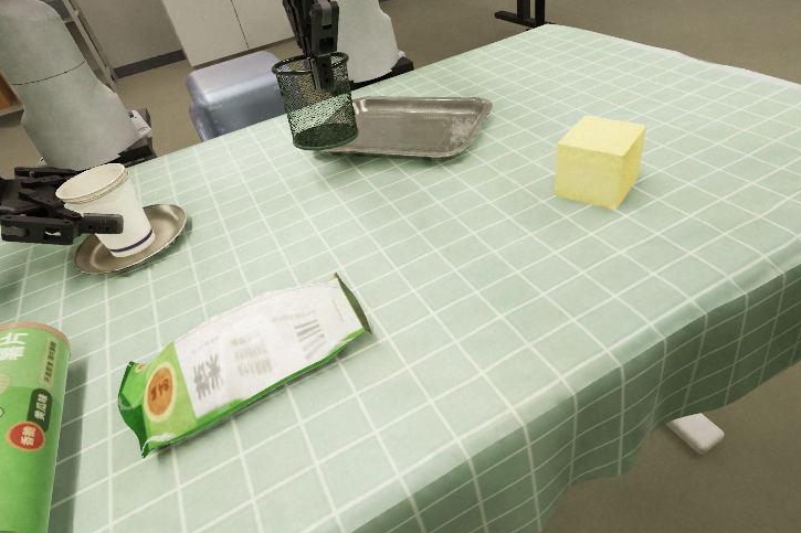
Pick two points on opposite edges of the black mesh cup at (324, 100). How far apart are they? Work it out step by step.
True size ≈ 8.1 cm
Opposite edges: (283, 106), (351, 97)
Size in the image = √((351 − 283)² + (106 − 97)²) = 69 px
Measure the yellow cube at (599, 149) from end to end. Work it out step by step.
True size ≈ 9.8 cm
Opposite edges: (589, 203), (605, 118)
Size in the image = √((605 − 589)² + (203 − 118)²) = 86 px
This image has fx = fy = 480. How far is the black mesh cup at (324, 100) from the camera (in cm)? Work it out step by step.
Distance from the camera = focal length × true size ÷ size in the image = 480 × 8.1 ÷ 69 = 56.3 cm
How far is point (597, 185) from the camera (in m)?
0.520
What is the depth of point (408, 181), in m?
0.633
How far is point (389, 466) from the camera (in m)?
0.343
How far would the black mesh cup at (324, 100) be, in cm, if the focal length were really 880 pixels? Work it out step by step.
Distance from the camera = focal length × true size ÷ size in the image = 880 × 8.1 ÷ 69 = 103.3 cm
